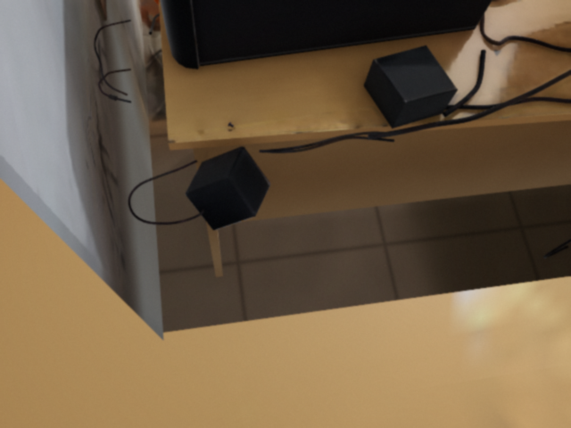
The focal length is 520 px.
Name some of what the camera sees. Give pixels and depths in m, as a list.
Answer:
- dark cord [112, 96]: 0.664 m
- black cable [467, 96]: 0.668 m
- black speaker [233, 178]: 0.600 m

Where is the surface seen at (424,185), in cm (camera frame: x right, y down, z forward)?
(26.2, -5.3, 98.8)

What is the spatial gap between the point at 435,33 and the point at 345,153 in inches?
8.35

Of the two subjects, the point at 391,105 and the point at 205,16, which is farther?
the point at 391,105

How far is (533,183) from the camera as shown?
106.7 centimetres

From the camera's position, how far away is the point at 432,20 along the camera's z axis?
68.4 cm

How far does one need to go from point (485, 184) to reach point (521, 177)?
7.0cm

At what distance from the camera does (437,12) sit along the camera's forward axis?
2.197 ft

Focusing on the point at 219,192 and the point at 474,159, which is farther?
the point at 474,159

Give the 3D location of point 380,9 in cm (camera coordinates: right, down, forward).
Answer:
(11.6, -25.0, 64.1)

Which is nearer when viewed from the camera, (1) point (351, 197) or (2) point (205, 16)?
(2) point (205, 16)

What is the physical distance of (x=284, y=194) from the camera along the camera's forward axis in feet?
3.034

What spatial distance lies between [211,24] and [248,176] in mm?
179

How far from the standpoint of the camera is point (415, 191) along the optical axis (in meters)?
1.007

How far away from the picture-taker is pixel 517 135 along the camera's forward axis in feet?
2.765

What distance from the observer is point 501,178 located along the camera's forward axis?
1015 millimetres

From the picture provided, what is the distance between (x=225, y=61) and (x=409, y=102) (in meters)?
0.237

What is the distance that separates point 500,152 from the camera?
0.893 metres
